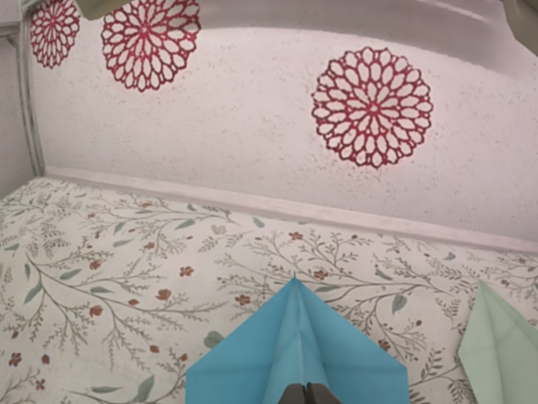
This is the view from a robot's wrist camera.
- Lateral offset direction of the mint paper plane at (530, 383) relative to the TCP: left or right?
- right
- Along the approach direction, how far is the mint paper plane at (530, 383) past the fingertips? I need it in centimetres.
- 5.9 cm
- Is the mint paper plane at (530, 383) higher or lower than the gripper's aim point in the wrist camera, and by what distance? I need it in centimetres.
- down by 8.8 cm
